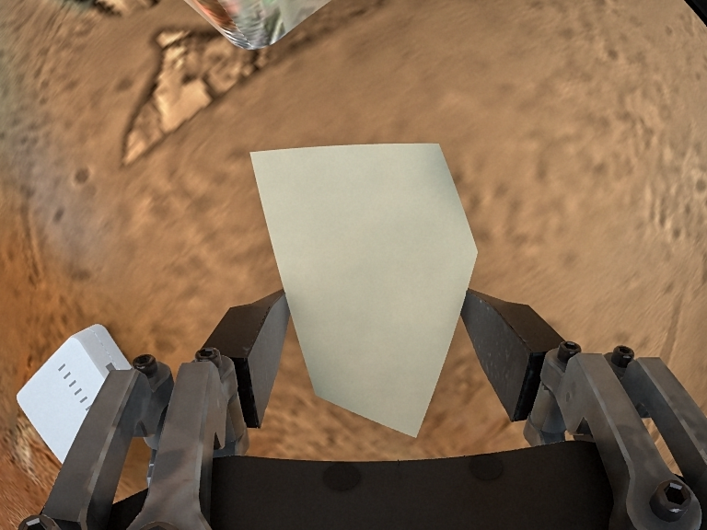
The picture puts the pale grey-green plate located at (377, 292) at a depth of 4.7 inches.
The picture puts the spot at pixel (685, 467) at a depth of 1.2 inches.
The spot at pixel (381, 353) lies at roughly 4.9 inches from the camera.
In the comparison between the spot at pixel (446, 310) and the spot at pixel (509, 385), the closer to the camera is the spot at pixel (509, 385).
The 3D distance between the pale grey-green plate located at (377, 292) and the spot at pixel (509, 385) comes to 2.1 inches.
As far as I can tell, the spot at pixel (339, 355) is 4.9 inches from the camera.
